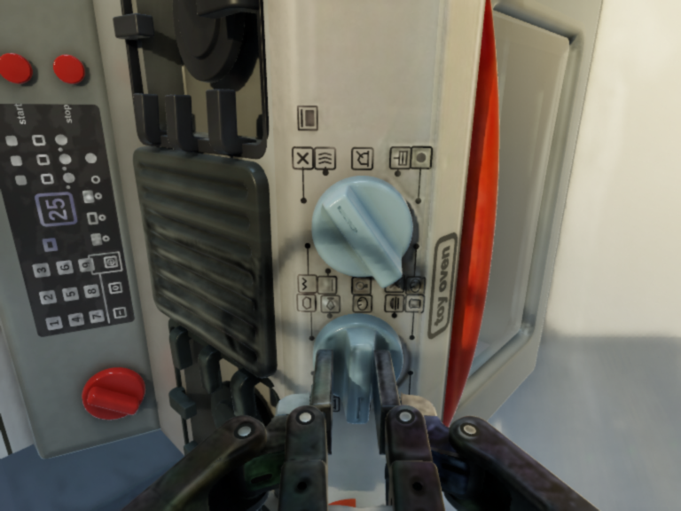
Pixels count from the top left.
Out of the spot at pixel (438, 102) and the spot at pixel (283, 444), which one is the farther away?
spot at pixel (438, 102)
From this vantage point, how far off is the spot at pixel (279, 445)? Report lengths in cm. Roughly is fine. Digits only.
13
Estimate how far from the lens the spot at pixel (399, 239) is. Report lengths in cm. Roughly is fine. Digits only.
17
depth from camera for the spot at pixel (180, 1)
Report lengths in cm. Roughly is fine. Digits only.
20
dist the spot at pixel (438, 102) to the spot at pixel (399, 239)? Report lengths in cm. Roughly is fine. Digits only.
5
Estimate the distance that separates the spot at pixel (283, 444) and the spot at pixel (279, 294). Report lengths in cm. Roughly is fine. Digits only.
7
Report the point-to-point distance between the spot at pixel (320, 187) and the spot at pixel (279, 445). Report lengths in cm. Roughly is fine. Digits only.
9
